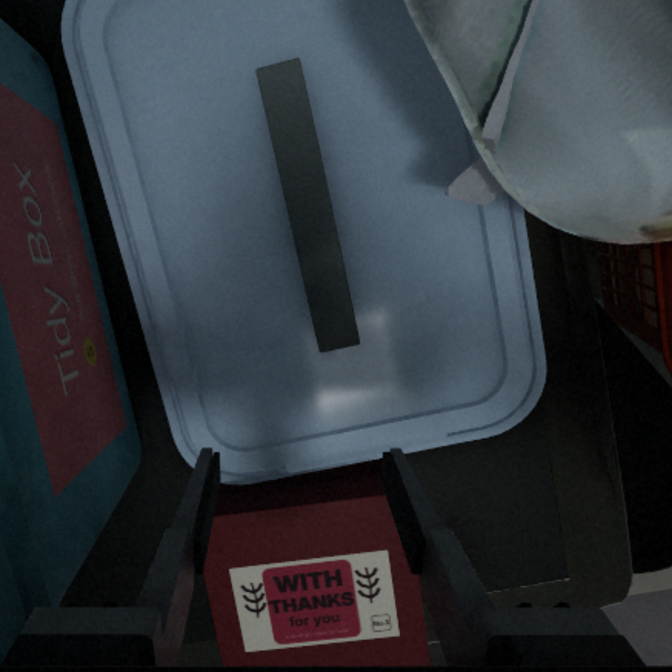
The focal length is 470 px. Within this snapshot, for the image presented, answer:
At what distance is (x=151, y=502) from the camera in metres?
0.264

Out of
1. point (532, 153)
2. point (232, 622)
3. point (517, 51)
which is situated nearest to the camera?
point (517, 51)

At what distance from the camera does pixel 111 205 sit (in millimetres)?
217

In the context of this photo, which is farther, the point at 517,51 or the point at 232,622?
the point at 232,622

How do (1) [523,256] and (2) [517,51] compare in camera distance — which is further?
(1) [523,256]

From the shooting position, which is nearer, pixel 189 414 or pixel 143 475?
pixel 189 414

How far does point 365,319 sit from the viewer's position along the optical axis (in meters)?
0.233

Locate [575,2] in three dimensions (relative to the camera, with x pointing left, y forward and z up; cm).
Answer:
(-6.4, 13.4, 9.1)

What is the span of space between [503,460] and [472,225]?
13.2 centimetres

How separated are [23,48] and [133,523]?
25.0 centimetres

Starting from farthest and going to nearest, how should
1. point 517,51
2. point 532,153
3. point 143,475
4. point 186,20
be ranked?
point 143,475
point 186,20
point 532,153
point 517,51

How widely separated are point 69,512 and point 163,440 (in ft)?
0.311

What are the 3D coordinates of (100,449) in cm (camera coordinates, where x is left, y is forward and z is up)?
(10.4, 19.7, -5.1)

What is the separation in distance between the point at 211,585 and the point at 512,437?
178 mm

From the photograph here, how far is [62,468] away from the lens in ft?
0.531

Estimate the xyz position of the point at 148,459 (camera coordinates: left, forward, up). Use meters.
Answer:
(0.108, 0.259, -0.071)

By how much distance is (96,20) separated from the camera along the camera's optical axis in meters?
0.195

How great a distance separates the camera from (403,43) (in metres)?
0.210

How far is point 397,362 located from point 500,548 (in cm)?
13.4

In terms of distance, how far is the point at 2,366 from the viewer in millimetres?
136

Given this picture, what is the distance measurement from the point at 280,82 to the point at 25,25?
135mm

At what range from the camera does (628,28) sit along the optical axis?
5.44 inches

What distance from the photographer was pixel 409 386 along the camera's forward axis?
0.241 m
